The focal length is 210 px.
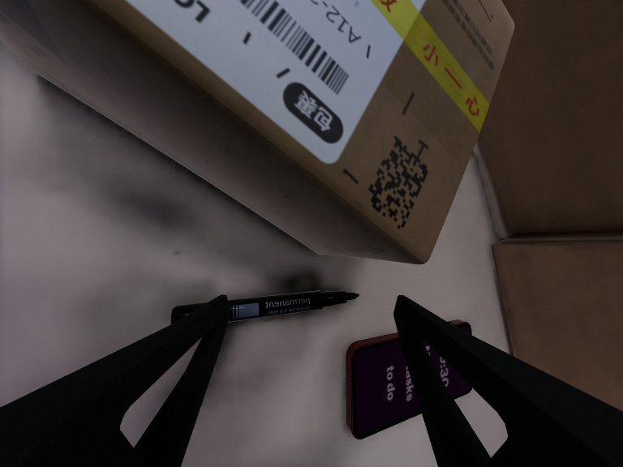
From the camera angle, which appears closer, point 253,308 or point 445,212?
point 445,212

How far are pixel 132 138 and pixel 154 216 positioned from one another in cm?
5.0

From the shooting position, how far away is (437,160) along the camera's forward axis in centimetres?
8.3

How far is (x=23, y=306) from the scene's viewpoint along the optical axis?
108 millimetres

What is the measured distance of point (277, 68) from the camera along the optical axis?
0.060 m

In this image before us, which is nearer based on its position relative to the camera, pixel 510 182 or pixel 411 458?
pixel 411 458

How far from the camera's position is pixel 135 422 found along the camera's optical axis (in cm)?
12.4

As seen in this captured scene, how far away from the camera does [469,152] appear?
9.0cm

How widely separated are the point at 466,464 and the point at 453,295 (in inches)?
7.77

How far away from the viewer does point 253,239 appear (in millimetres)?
154

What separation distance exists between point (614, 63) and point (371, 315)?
0.272 metres

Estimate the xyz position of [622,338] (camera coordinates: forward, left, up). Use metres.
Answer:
(0.188, -0.280, -0.094)

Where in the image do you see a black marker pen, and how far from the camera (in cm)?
(279,303), 14.5 cm

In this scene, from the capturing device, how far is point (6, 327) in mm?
106

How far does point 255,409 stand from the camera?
0.490 ft

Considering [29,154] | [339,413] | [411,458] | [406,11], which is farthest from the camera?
[411,458]

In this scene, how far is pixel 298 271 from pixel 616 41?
0.294m

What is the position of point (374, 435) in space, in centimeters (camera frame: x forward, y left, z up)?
(18.6, -5.6, -18.0)
